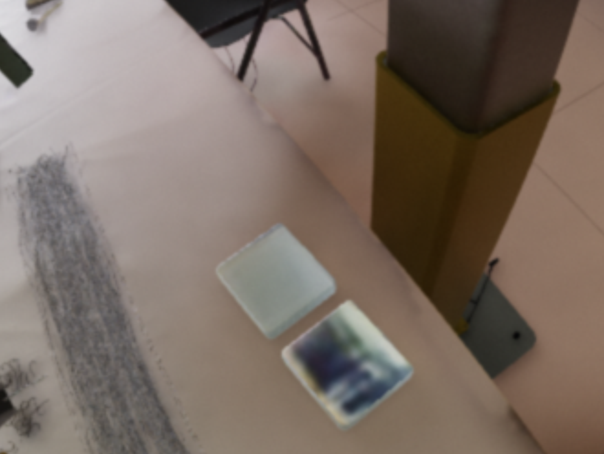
Query: Compute the depth of the black folding chair @ (215, 0) in camera coordinates. Answer in m. A rough figure will do. Digits only.
Result: 1.41
Query: Compute the depth of the translucent flat box @ (280, 282) in camera coordinates. Answer in m. A rough figure will do. Digits only.
Result: 0.40
Query: The translucent flat box @ (280, 282) — how wide is it in reality, in m? A rough figure will do. Digits only.
Result: 0.07
